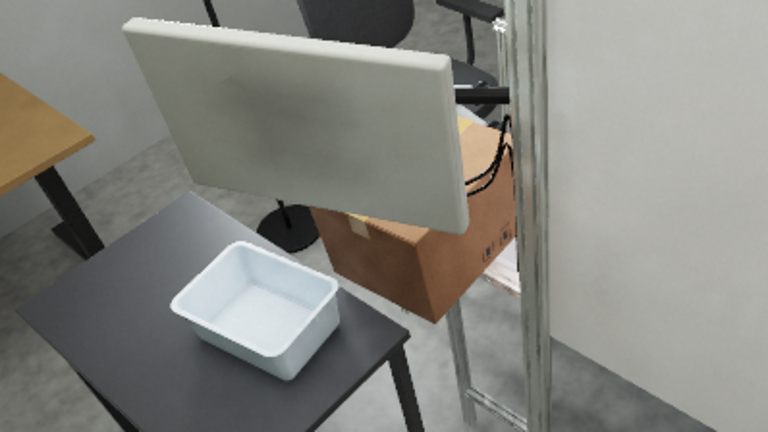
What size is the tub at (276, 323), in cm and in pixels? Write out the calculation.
Actual span: about 30.7 cm
Edges: (198, 274), (325, 337)
Span in pixels = sqrt((325 - 198)^2 + (337 - 274)^2) = 142 px
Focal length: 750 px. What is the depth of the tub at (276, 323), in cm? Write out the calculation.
Distance from the camera = focal length * actual span / span in pixels = 750 * 30.7 / 142 = 162.1 cm
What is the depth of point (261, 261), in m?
1.64
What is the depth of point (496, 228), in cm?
161.2
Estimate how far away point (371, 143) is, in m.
1.13
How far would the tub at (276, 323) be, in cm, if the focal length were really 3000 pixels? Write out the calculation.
Distance from the camera = focal length * actual span / span in pixels = 3000 * 30.7 / 142 = 648.6 cm
